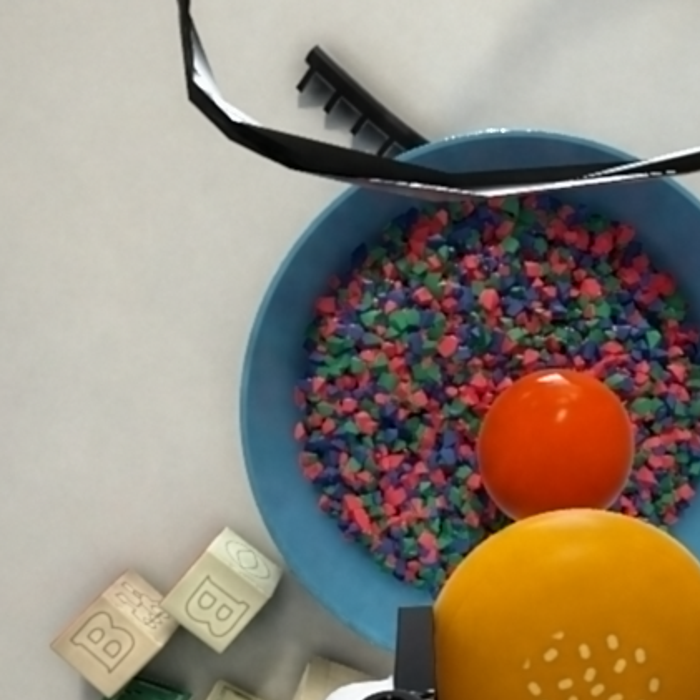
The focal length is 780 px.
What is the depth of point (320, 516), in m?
0.273
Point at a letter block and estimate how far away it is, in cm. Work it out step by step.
Pixel: (142, 630)
Opposite edges: (89, 605), (146, 662)
Size in pixels = √((146 - 89)² + (662 - 605)²) = 81 px
Real size ≈ 3.0 cm
Distance from the camera = focal length × real size / size in pixels = 780 × 3.0 / 81 = 28.9 cm
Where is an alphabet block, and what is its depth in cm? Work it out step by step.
Pixel: (236, 592)
Opposite edges: (189, 629), (257, 550)
Size in pixels = √((257 - 189)² + (629 - 550)²) = 104 px
Real size ≈ 4.0 cm
Distance from the camera = focal length × real size / size in pixels = 780 × 4.0 / 104 = 30.0 cm
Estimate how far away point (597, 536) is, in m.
0.148
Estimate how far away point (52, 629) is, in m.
0.320
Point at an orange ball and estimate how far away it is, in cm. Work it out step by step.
Pixel: (534, 429)
Opposite edges: (477, 453), (632, 432)
Size in pixels = √((632 - 477)² + (453 - 432)²) = 156 px
Real size ≈ 4.8 cm
Distance from the camera = focal length × real size / size in pixels = 780 × 4.8 / 156 = 24.0 cm
